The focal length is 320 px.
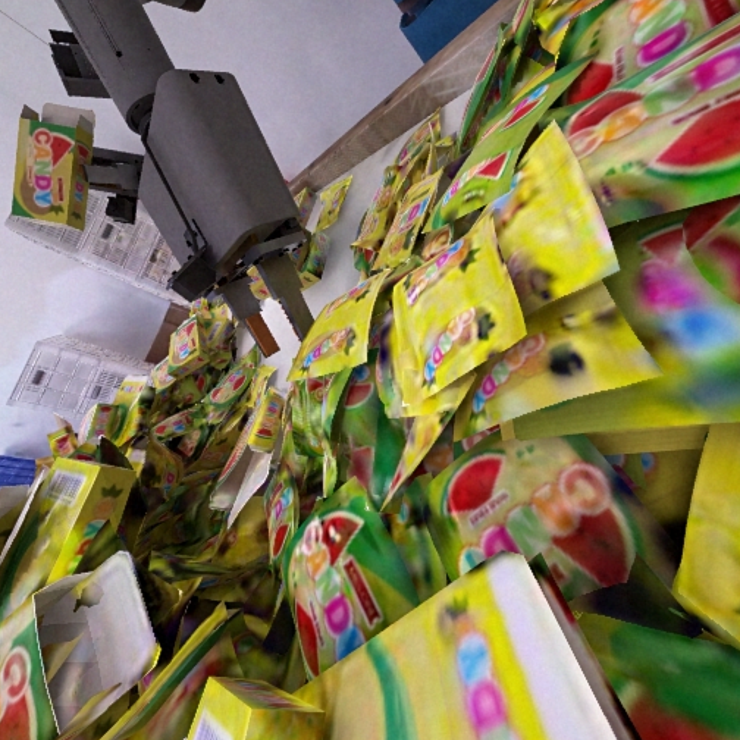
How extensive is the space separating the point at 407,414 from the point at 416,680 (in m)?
0.076

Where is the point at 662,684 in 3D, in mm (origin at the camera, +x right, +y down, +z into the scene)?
(60, 64, 64)

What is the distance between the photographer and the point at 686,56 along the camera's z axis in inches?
3.19

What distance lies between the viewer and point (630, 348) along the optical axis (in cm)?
7.3

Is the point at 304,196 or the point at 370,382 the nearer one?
the point at 370,382

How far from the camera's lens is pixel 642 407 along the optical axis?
76 millimetres

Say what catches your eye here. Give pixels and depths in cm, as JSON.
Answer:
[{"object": "green candy packet", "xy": [486, 187], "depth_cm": 11.5}]

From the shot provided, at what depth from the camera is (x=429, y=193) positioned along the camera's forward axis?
0.175 meters

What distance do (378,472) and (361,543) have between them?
0.090 ft

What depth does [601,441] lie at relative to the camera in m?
0.094

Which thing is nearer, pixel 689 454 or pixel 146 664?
pixel 689 454

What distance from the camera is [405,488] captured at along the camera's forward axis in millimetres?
128

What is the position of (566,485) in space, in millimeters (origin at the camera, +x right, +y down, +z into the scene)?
(55, 32, 88)

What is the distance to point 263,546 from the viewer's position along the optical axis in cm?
20.2

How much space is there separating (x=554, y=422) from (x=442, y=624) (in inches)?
2.37

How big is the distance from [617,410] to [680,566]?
0.038 metres

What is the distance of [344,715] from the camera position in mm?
82

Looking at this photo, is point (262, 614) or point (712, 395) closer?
point (712, 395)
